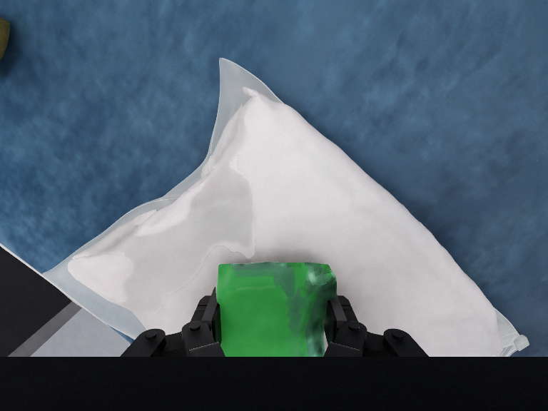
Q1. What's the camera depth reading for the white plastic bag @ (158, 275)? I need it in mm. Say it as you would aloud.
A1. One hundred ninety-seven millimetres.

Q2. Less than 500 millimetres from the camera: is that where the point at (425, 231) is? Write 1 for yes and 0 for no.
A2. 1

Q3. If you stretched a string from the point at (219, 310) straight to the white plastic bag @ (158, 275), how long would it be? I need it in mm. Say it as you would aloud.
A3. Fifty-one millimetres.

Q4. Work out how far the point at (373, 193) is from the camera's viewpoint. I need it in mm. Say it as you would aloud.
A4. One hundred eighty-eight millimetres.

